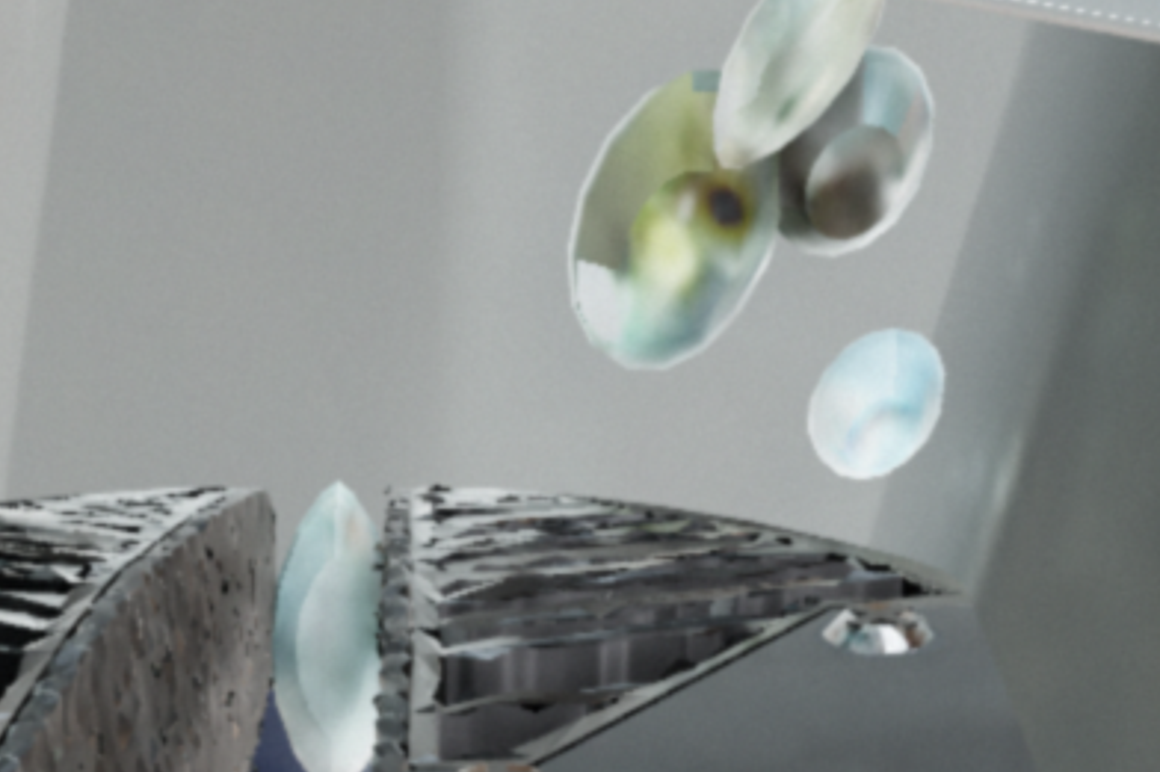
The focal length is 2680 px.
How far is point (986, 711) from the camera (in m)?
0.106
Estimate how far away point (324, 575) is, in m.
0.166
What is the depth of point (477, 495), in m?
0.156
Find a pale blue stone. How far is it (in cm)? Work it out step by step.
Location: (865, 418)
Edge pixels: (822, 458), (934, 346)
Span in the image = sqrt((934 - 822)^2 + (458 - 346)^2) = 158 px
True span ≈ 1.2 cm
Distance from the camera = focal length * true span / span in the image = 2680 * 1.2 / 158 = 20.4 cm
